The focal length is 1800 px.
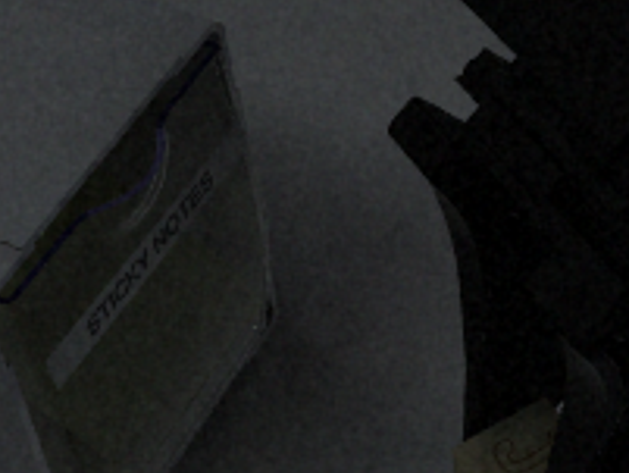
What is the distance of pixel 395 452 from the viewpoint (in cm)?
56.6

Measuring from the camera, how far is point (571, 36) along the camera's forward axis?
0.318 metres

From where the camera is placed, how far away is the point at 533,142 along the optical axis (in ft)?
1.239

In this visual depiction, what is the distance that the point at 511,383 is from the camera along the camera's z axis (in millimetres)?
456

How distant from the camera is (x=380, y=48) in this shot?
0.690 metres

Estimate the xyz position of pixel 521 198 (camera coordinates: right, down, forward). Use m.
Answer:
(0.043, -0.008, 0.374)

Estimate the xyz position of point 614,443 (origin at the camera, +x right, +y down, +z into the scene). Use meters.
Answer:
(0.071, 0.049, 0.427)

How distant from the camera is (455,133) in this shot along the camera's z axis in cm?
39.9

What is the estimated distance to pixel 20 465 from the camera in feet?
1.628

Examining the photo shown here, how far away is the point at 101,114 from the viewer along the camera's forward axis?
18.80 inches

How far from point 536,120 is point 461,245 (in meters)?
0.059

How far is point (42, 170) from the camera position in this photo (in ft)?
1.529

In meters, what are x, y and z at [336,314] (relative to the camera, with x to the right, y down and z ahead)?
(0.007, 0.026, 0.605)
